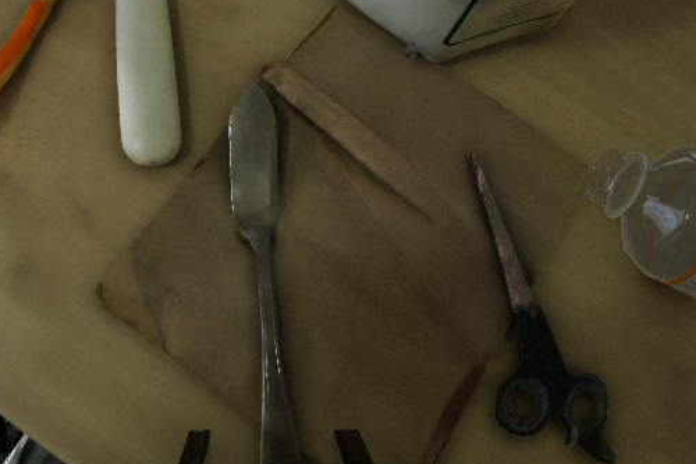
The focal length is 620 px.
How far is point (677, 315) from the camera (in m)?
0.280
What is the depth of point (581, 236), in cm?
29.5
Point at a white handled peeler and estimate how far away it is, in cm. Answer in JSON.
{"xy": [139, 78], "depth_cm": 29.2}
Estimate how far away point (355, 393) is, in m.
0.252
